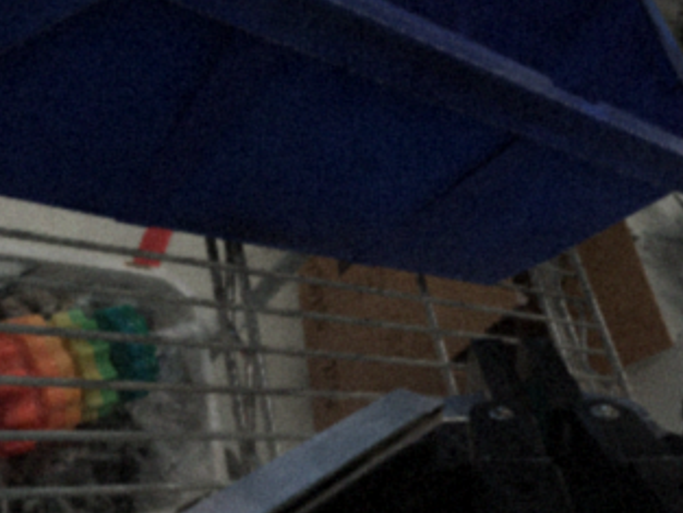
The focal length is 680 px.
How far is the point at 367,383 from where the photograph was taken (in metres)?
1.08

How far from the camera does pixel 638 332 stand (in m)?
1.08

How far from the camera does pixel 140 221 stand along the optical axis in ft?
0.94

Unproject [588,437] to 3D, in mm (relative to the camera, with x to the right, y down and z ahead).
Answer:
(42, 32, 112)

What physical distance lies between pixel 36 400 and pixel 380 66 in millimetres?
524

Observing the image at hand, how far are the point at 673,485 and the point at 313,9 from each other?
15.2cm

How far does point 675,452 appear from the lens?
116 millimetres

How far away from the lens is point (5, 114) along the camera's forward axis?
22.3 centimetres

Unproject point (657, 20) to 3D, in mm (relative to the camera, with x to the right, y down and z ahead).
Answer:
(157, -110, 373)

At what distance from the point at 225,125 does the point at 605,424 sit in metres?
0.17

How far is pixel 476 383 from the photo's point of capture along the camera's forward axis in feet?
0.50

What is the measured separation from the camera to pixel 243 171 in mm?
265

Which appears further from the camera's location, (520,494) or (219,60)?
(219,60)

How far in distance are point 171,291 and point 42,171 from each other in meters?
0.60

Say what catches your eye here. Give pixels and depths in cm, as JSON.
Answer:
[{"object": "blue plastic bin", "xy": [166, 66], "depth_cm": 21.6}]

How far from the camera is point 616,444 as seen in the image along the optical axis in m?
0.11
